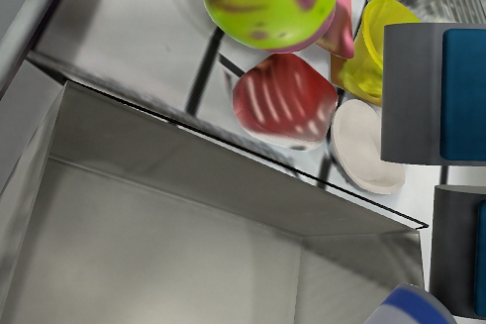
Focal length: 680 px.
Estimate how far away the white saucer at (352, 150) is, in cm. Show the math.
Actual size ≈ 4.4 cm
Edges: (342, 103), (384, 193)
Size in pixels = √((384 − 342)² + (193 − 103)²) = 99 px
Distance from the camera = focal length × actual size / size in pixels = 680 × 4.4 / 99 = 30.2 cm
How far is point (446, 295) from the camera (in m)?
0.135
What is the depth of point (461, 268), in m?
0.133
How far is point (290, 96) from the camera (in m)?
0.297
